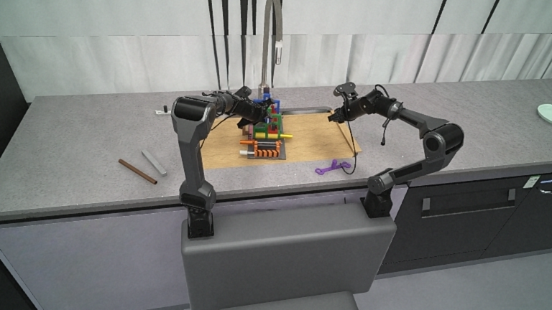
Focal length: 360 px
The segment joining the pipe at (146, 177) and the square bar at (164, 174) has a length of 6 cm.
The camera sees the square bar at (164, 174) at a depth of 120 cm.
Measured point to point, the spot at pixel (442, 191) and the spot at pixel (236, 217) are 85 cm apart.
